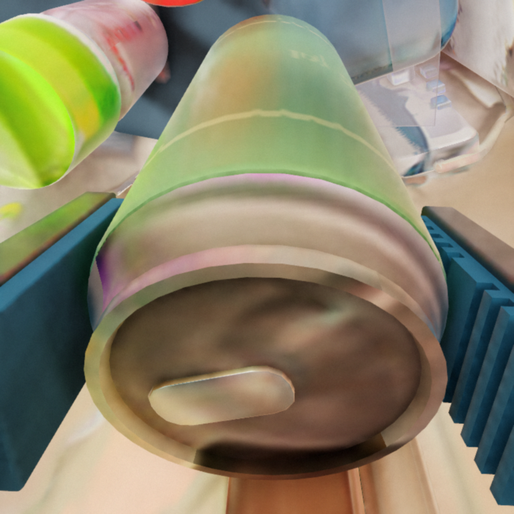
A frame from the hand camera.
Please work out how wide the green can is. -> 4.3 cm
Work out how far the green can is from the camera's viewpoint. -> 4.8 cm
